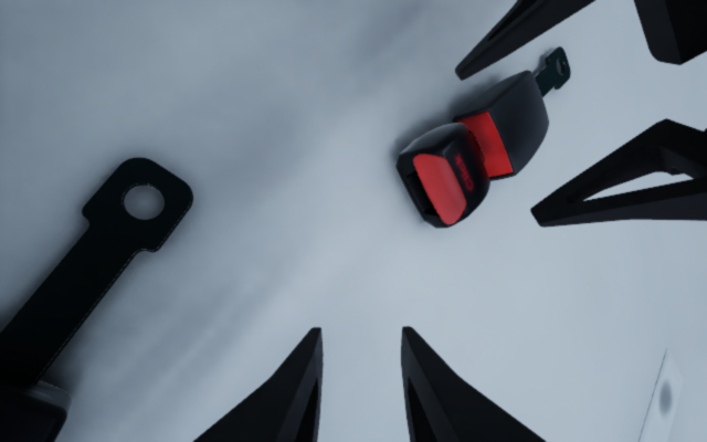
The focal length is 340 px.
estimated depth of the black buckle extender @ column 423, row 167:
7.3 inches.
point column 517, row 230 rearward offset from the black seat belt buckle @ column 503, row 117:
2.4 inches.
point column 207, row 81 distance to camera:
5.9 inches.
